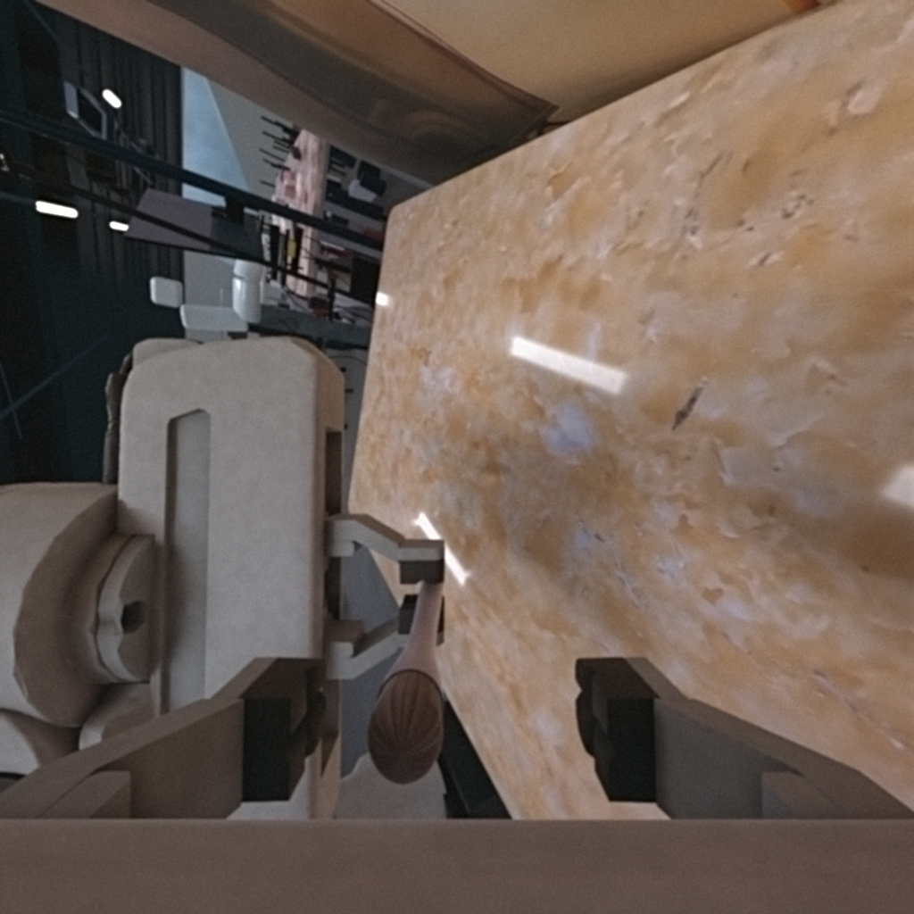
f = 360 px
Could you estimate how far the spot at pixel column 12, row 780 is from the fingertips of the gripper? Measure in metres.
0.145 m.

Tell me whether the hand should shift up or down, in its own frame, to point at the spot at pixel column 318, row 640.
Down.

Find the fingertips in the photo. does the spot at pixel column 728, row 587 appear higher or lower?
Higher.

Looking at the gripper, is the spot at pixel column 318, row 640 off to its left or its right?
Left.

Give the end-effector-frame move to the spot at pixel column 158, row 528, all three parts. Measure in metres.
Left by 0.107 m; up by 0.028 m; forward by 0.046 m.

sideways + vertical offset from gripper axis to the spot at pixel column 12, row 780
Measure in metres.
Left by 0.134 m; down by 0.045 m.

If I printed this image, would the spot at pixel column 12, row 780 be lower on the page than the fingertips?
Yes.

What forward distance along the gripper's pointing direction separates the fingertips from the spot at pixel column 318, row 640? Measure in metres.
0.051 m.

